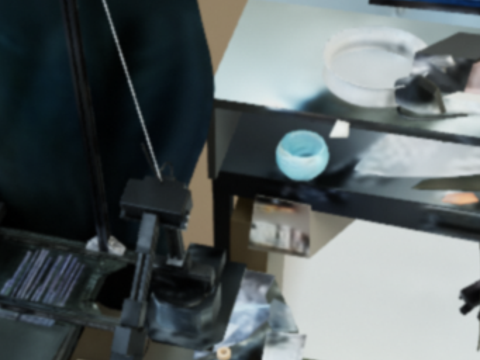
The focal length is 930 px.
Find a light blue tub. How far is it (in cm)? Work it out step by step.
Position in the image: (301, 149)
Edge pixels: (275, 156), (327, 156)
Apparent size = 327 - 275 = 52 px
Actual size: about 10.7 cm
Distance = focal length * actual size / apparent size = 930 * 10.7 / 52 = 191.4 cm
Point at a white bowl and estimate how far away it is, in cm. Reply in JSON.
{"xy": [352, 61], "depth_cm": 187.7}
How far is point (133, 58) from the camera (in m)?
1.52
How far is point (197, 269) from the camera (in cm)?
158.6
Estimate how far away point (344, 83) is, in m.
1.76
